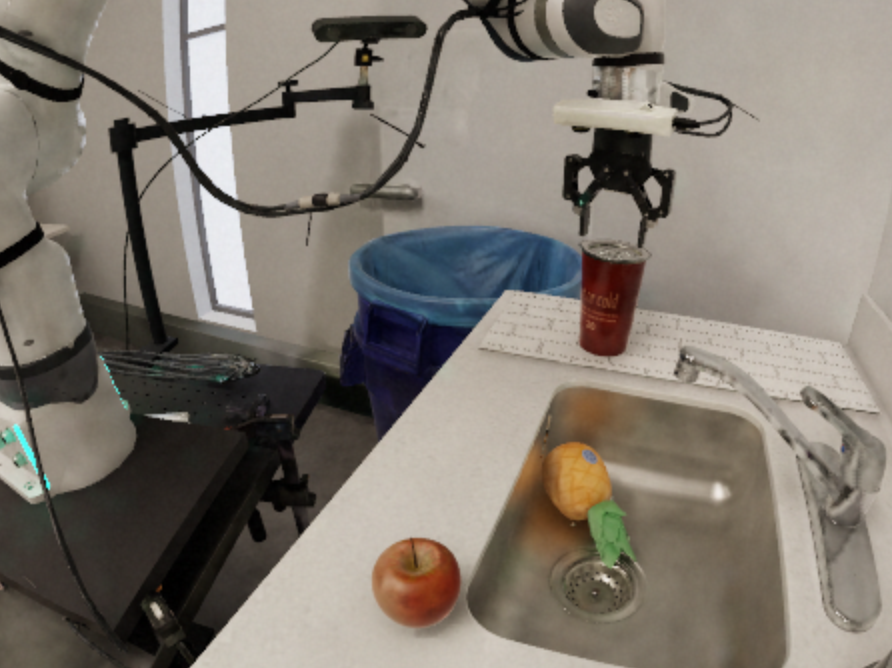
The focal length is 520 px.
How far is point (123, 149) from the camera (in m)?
0.624
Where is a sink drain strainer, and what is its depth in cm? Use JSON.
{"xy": [593, 583], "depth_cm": 56.8}
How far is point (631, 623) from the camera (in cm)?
48.3
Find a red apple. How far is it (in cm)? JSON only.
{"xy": [403, 577], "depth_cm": 32.1}
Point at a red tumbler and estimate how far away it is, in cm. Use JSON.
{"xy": [619, 285], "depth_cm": 63.6}
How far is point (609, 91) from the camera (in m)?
0.541
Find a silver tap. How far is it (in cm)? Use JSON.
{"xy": [843, 499], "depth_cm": 36.9}
